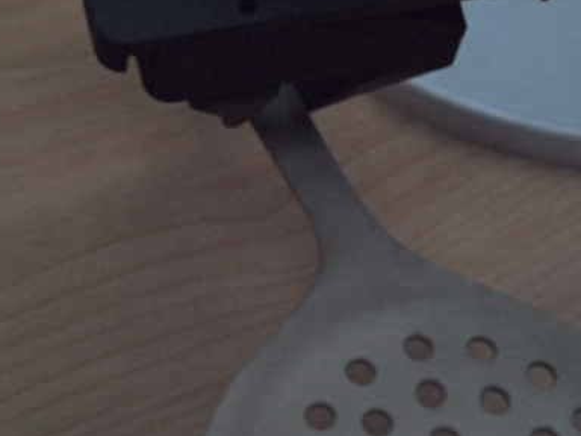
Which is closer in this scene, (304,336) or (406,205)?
(304,336)

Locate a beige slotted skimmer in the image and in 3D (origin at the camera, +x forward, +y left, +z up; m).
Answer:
(347,324), at (0.436, -0.012, -0.022)

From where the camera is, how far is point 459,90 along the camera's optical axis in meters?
0.617

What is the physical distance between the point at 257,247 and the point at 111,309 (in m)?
0.046

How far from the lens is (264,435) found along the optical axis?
0.420 meters

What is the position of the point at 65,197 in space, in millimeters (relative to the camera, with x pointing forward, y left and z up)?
(581, 62, 6)

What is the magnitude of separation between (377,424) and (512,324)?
2.95 inches

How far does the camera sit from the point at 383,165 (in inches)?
23.49

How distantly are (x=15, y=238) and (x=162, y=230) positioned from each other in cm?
3.9

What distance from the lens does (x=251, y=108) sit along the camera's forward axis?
0.481 metres

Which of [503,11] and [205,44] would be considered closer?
[205,44]

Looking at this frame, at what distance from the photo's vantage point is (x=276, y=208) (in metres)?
0.578

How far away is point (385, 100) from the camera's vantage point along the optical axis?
623mm

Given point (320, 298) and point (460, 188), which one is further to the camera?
point (460, 188)

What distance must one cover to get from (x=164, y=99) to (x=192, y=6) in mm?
27

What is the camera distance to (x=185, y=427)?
1.645 feet

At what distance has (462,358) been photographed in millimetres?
431

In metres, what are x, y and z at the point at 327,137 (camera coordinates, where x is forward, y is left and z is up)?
(0.609, -0.011, 0.023)
